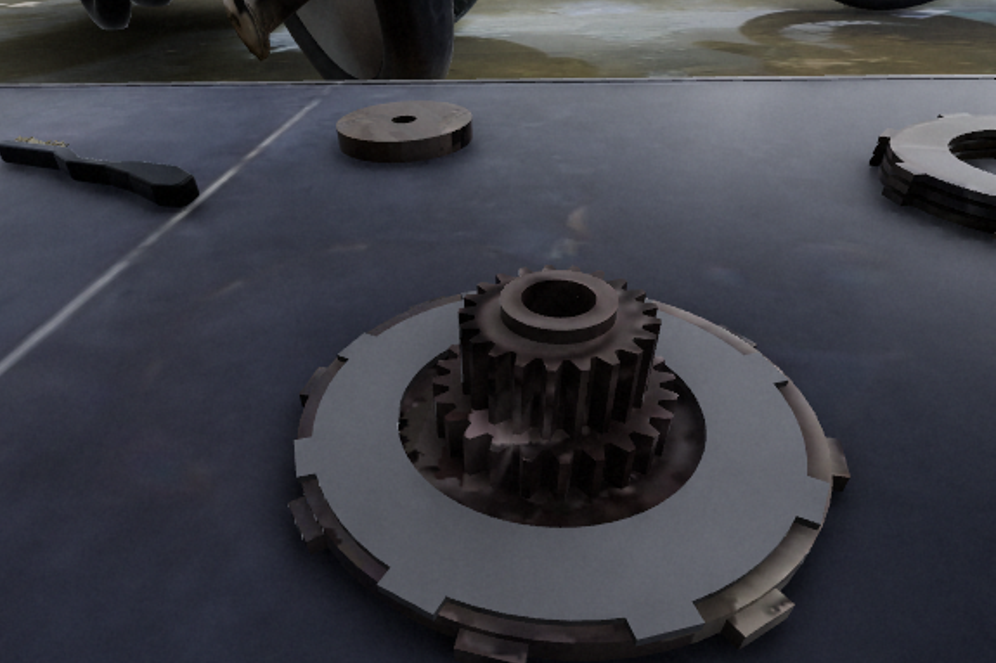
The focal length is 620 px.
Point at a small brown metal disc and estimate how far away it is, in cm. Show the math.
Location: (371, 141)
Endpoints: (337, 131), (472, 131)
Apparent size = 472 - 337 = 135 px
Actual size ≈ 6.1 cm
Depth = focal length · actual size / apparent size = 620 · 6.1 / 135 = 28.0 cm
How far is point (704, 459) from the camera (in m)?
0.12
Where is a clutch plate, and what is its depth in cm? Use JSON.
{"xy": [911, 144], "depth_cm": 22.6}
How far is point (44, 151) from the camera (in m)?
0.28
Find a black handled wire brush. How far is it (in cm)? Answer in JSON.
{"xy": [153, 180], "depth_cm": 24.5}
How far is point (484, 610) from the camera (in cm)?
9.7
